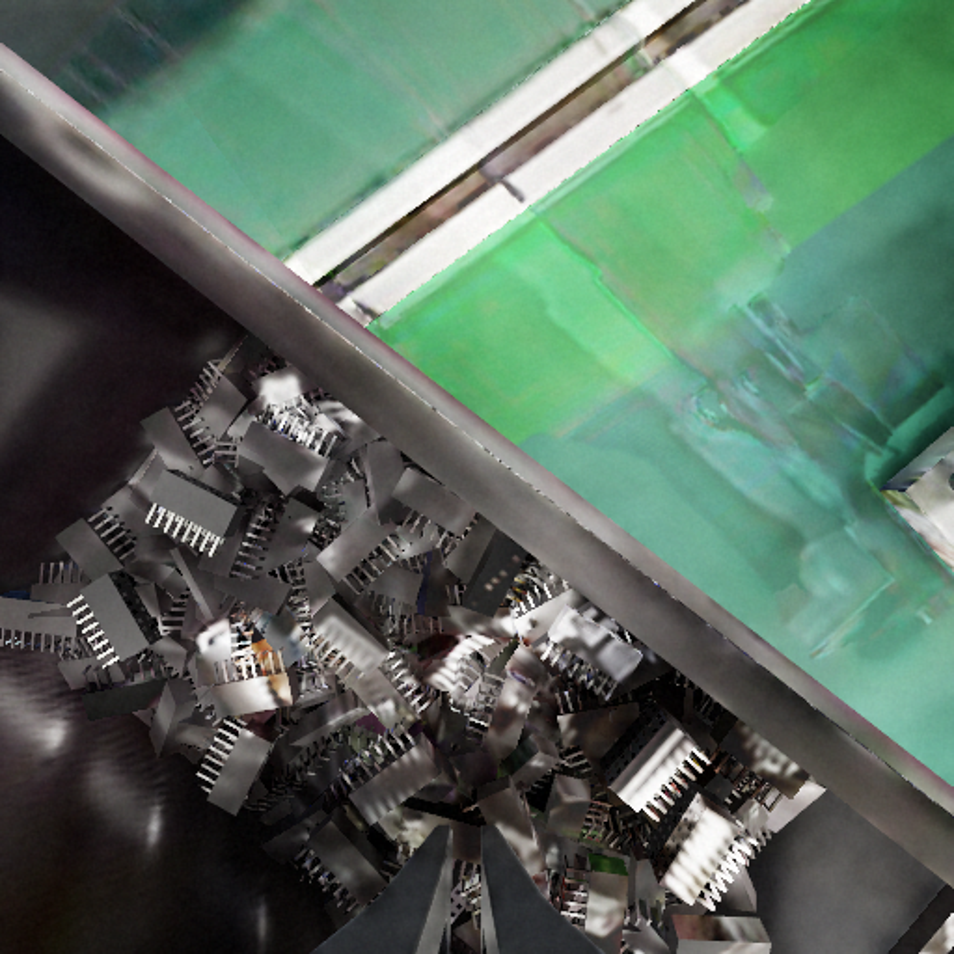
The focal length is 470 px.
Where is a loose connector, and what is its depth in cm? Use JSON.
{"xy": [602, 653], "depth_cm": 11.2}
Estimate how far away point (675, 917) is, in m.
0.110
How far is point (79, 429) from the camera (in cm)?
11.1
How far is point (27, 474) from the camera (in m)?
0.107
